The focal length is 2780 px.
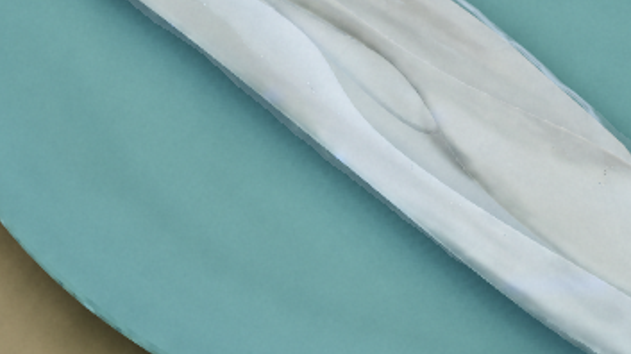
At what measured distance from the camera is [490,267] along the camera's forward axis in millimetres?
576

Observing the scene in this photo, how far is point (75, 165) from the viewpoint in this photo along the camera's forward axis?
596mm

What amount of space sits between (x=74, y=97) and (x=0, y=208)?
0.041 meters

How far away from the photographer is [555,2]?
2.074 feet

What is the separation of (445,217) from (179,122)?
0.066m

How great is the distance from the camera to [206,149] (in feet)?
1.986

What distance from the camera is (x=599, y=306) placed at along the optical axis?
1.874ft

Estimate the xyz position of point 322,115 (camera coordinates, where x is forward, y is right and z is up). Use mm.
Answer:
(599, 2, 13)

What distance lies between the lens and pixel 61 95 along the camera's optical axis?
609mm

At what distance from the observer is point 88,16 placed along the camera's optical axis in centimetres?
62.5

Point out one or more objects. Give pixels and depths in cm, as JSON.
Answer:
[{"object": "wrapped white napkin", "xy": [444, 65], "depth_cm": 60.4}]

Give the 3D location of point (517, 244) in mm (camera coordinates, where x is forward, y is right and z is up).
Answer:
(580, 42, -14)

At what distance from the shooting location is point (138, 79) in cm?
61.6

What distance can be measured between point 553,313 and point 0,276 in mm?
118
